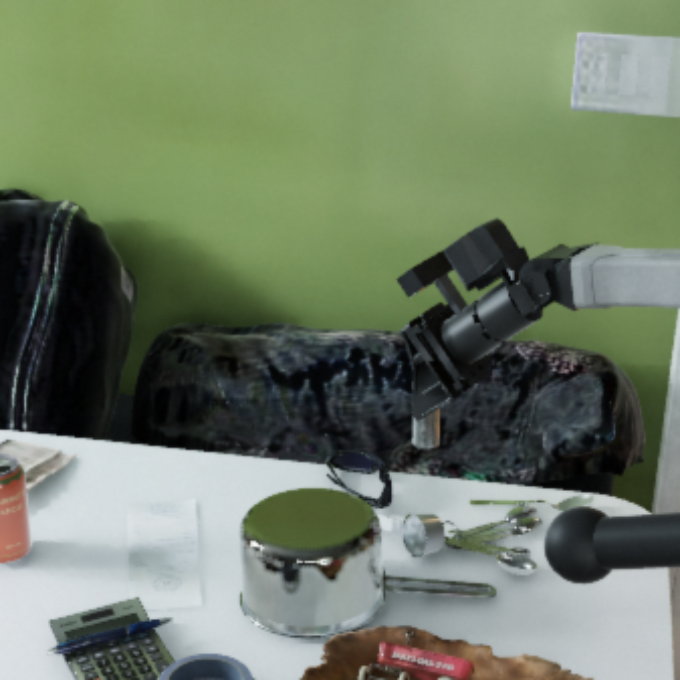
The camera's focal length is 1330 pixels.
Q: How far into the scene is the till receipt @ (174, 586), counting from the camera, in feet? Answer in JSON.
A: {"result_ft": 5.1}
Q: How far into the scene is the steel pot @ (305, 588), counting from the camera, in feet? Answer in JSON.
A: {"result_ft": 4.7}
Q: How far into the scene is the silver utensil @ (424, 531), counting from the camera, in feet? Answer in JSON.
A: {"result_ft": 5.4}
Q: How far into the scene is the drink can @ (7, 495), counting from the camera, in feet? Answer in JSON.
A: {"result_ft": 5.1}
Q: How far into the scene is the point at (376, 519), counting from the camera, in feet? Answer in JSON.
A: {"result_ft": 4.9}
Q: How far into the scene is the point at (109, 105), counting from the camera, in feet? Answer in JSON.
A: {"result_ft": 7.7}
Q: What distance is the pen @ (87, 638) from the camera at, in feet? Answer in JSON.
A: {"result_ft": 4.6}
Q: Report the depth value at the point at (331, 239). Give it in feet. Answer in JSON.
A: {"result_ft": 7.7}
